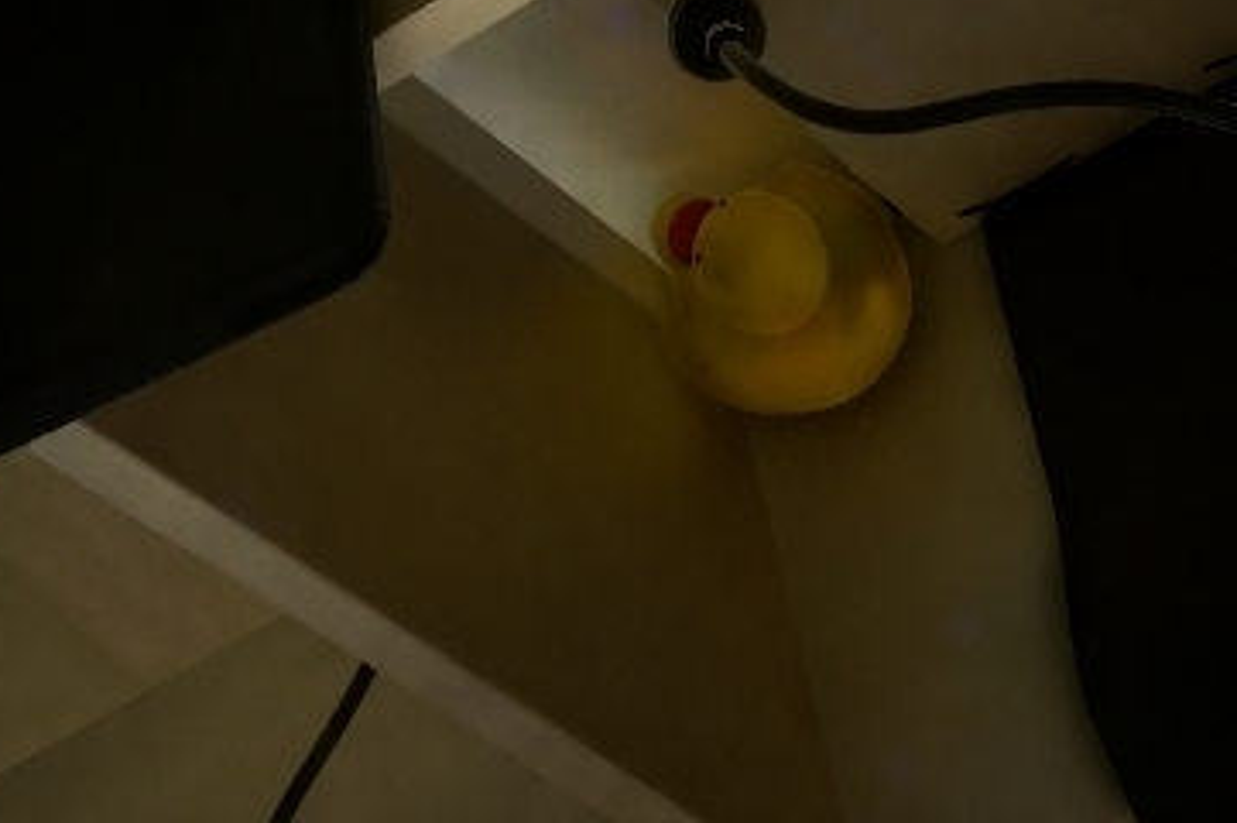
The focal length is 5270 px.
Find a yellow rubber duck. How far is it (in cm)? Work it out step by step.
Location: (793, 334)
Edges: (760, 185), (822, 411)
Span in pixels = √((822 - 760)² + (411 - 185)²) = 234 px
Physical span ≈ 7.9 cm
Depth = focal length · physical span / span in pixels = 5270 · 7.9 / 234 = 177.9 cm
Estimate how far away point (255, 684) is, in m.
1.86
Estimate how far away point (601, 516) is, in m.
1.64
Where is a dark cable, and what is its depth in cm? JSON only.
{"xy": [334, 725], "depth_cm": 167.8}
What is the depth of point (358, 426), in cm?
151.9
